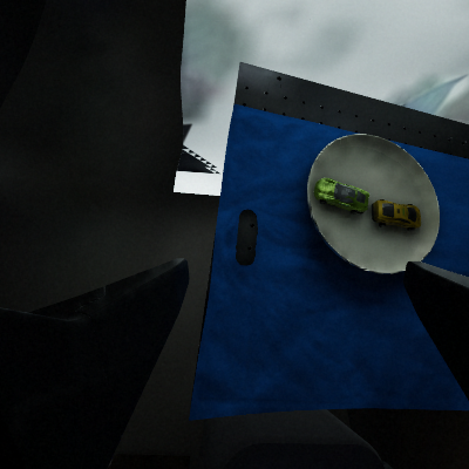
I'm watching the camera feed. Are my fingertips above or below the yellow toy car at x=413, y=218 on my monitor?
below

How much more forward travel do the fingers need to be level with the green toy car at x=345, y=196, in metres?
roughly 0.26 m

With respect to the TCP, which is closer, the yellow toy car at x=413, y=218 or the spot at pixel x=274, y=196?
the spot at pixel x=274, y=196

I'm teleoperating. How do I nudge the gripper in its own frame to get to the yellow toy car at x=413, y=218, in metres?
right 0.18 m, down 0.06 m, forward 0.27 m

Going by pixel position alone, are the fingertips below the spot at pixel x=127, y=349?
no

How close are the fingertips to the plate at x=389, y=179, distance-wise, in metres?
roughly 0.36 m

